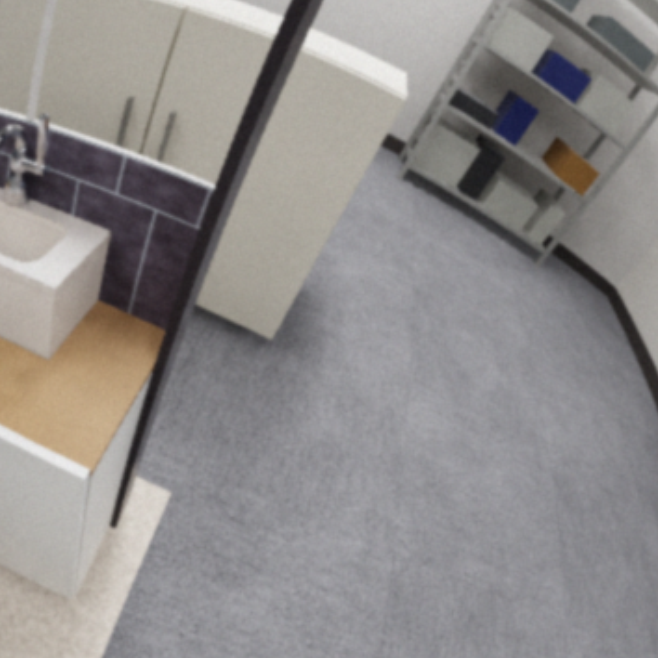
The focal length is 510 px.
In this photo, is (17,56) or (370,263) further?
(370,263)

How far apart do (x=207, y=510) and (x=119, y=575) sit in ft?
0.728

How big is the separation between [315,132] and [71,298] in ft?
2.120

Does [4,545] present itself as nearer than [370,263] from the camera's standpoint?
Yes

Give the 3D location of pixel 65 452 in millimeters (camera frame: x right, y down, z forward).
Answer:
(-238, 107, 405)

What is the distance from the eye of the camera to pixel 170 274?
0.523m

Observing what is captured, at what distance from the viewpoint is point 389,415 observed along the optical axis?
1.351 meters

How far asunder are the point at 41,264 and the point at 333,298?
123.9 centimetres

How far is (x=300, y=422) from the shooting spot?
1181 mm

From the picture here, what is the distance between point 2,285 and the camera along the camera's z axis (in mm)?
413

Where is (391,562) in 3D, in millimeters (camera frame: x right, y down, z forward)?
(147, 499, 1015)

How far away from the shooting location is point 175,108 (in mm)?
949

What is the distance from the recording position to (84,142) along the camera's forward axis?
440 mm

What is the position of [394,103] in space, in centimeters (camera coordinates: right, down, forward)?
(13.3, -42.8, 89.6)

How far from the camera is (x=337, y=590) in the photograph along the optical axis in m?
0.908

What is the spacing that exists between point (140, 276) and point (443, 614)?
3.086 ft

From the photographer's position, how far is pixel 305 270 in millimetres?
1142

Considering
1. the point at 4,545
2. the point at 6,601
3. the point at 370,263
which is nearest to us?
the point at 4,545

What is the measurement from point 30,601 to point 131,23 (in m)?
1.085

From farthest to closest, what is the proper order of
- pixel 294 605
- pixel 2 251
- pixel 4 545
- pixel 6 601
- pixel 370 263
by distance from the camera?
pixel 370 263 → pixel 294 605 → pixel 6 601 → pixel 4 545 → pixel 2 251

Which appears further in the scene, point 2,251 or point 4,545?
point 4,545

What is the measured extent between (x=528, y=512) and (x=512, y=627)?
15.52 inches

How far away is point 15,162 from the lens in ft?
1.427
